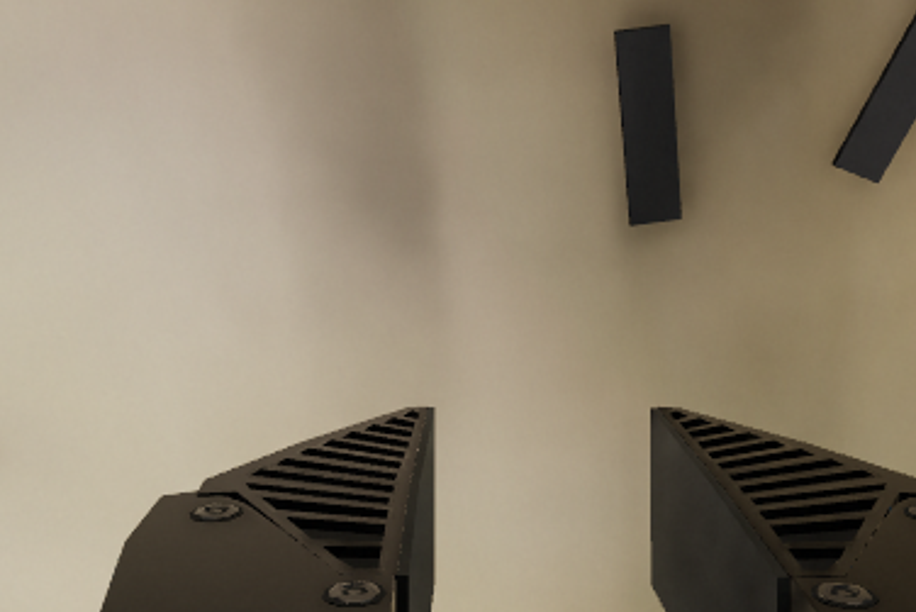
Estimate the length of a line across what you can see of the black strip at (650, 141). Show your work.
Actual size ≈ 3.8 cm
Edges: (641, 27), (657, 221)
Size in the image = √((657 - 641)² + (221 - 27)²) = 195 px
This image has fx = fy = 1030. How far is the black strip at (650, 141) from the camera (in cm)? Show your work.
Depth = focal length · actual size / size in the image = 1030 · 3.8 / 195 = 20.1 cm
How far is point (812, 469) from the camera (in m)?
0.129
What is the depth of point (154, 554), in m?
0.099
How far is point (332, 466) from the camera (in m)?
0.128
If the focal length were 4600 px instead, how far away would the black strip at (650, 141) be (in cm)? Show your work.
Depth = focal length · actual size / size in the image = 4600 · 3.8 / 195 = 89.6 cm
